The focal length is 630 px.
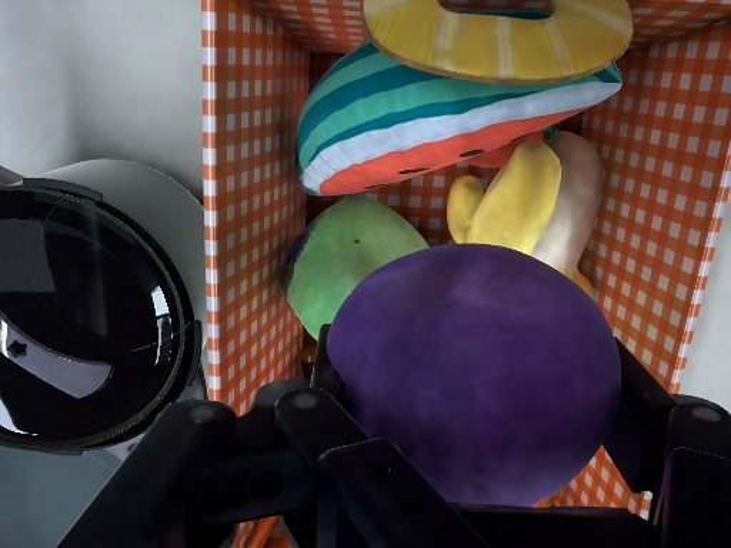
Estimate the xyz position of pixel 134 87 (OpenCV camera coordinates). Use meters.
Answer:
(-0.108, -0.087, 0.296)

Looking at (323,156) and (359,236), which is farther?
(359,236)

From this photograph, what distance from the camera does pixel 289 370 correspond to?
1.034 ft

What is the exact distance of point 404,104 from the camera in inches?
8.09

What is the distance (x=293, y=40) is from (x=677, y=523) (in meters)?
0.230

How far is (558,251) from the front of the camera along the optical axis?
0.263m

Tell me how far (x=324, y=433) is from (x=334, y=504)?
0.015m

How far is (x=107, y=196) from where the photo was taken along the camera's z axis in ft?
0.782

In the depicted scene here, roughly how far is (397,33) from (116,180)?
0.142 metres

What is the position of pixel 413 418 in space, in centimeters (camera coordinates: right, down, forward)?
(0.9, 2.7, 12.0)

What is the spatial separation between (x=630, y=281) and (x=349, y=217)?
120mm

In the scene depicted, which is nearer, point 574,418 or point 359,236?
point 574,418

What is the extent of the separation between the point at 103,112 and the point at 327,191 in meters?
0.121

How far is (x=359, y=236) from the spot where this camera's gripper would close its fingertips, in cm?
9.6

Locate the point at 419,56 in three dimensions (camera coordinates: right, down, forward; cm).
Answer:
(1.5, -6.0, 17.4)

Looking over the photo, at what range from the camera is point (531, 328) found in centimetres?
12.4

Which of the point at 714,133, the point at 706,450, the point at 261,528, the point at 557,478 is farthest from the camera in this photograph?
the point at 261,528

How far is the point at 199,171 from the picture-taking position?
1.015 feet

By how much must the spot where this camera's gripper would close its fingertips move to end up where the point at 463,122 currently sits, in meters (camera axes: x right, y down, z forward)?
(0.005, -0.069, 0.027)

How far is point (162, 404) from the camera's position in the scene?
27.4 cm

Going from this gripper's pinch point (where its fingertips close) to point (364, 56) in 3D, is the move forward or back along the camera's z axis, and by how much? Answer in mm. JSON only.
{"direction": "forward", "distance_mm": 44}

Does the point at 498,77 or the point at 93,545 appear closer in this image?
the point at 93,545

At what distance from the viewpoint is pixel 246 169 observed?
23.1 cm

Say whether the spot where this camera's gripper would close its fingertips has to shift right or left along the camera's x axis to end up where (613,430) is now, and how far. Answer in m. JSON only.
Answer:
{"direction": "right", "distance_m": 0.031}

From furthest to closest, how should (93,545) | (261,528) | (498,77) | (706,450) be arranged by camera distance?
(261,528) → (498,77) → (706,450) → (93,545)

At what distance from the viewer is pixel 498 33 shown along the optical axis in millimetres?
178

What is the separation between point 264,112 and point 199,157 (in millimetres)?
80
